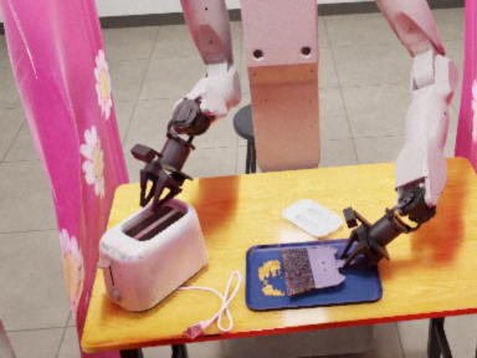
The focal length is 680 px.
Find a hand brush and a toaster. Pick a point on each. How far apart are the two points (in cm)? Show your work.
Hand brush: at (297, 277), depth ≈ 152.3 cm
Toaster: at (148, 247), depth ≈ 141.2 cm
Gap in the image plane ≈ 31.8 cm
Depth gap = 152.3 − 141.2 = 11.1 cm
Distance = √(gap in the image plane² + depth gap²) = √(31.8² + 11.1²) = 33.7 cm
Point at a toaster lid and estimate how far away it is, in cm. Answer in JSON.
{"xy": [313, 216], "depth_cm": 173.1}
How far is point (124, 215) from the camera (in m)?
1.779
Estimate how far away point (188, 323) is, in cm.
144.9
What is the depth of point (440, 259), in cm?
159.5
